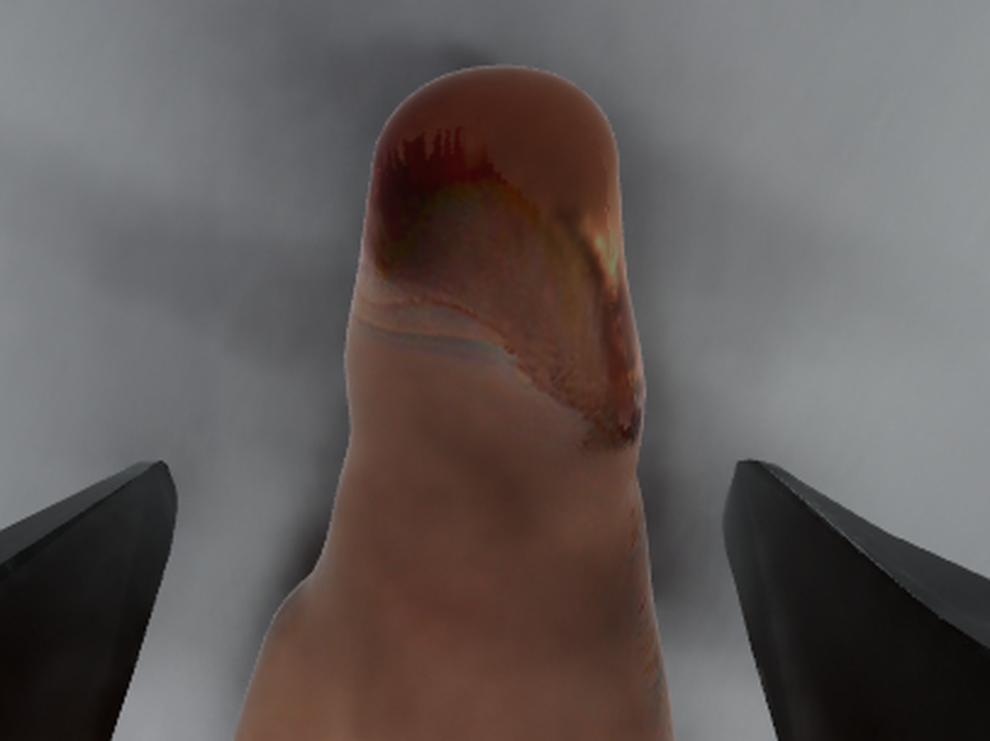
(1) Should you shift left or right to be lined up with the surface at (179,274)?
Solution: Left.
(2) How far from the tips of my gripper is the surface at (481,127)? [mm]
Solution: Approximately 55 mm.
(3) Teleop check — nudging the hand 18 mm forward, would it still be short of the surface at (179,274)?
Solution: Yes.
